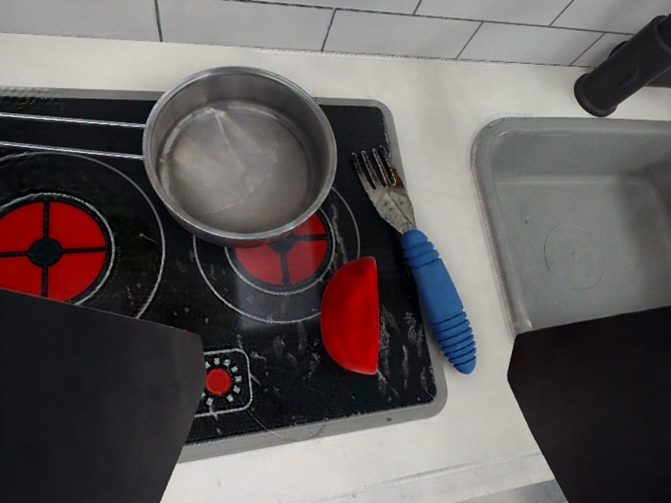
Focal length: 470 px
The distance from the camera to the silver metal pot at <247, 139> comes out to 269 mm.
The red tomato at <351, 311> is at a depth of 208 mm.
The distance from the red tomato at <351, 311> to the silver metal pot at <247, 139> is 124 mm.
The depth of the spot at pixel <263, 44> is 292 mm.
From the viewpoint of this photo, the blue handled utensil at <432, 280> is 258 mm away.
